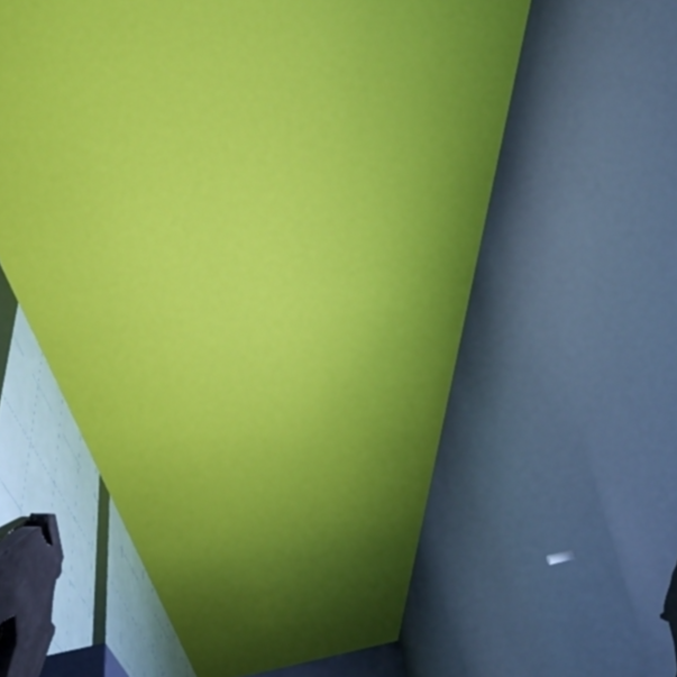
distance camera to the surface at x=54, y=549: 9.5 centimetres.
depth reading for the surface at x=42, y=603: 9.2 centimetres.
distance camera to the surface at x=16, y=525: 9.0 centimetres.
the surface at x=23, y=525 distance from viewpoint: 9.1 centimetres.
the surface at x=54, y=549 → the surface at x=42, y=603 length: 0.7 centimetres.
